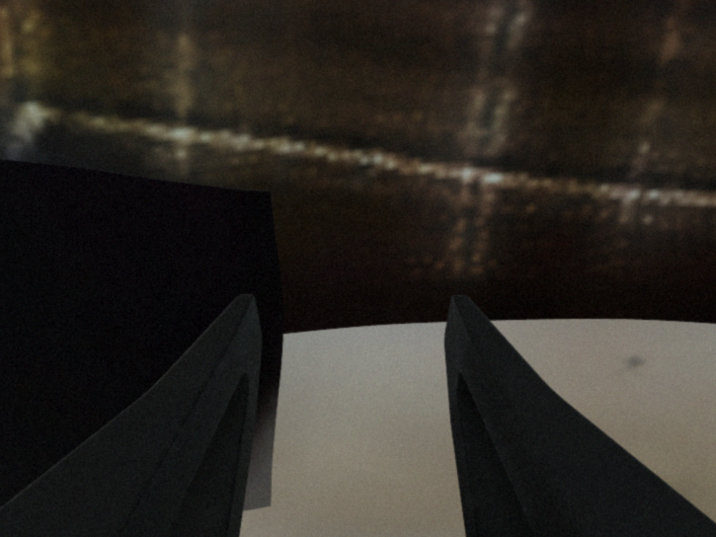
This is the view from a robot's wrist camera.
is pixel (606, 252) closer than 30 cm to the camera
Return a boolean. true
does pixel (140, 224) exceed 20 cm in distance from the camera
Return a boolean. false
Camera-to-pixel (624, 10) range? approximately 10.8 cm
